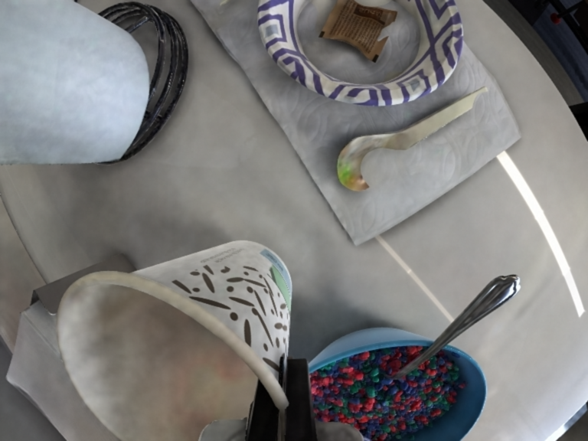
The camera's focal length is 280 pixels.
1. Robot self-check: advance 18 cm in gripper direction; still short of the patterned paper bowl located at (443,24)? Reply YES or NO.
NO
2. Robot self-check: advance 20 cm in gripper direction; still short of the brown small packet? Reply YES or NO.
NO
3. Robot self-check: advance 6 cm in gripper direction; still short of the black wire stand located at (154,115)? Reply YES or NO.
YES
4. To line the hand up with the black wire stand located at (154,115), how far left or right, and how far up or down, in cm? Tell me briefly.
Just 10.9 cm left and 12.1 cm up.
